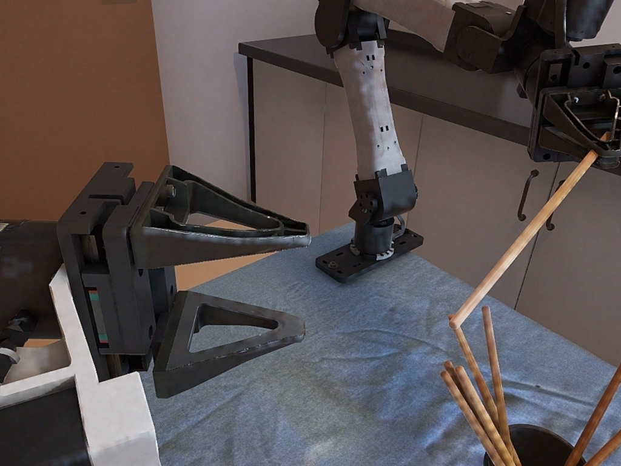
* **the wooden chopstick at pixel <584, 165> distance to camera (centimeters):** 37.3
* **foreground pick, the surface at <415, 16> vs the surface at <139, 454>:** surface at <139, 454>
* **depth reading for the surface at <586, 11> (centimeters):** 45.6
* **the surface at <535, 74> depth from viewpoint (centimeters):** 47.7
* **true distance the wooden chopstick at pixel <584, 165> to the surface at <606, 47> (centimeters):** 11.9
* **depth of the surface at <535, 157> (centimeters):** 46.4
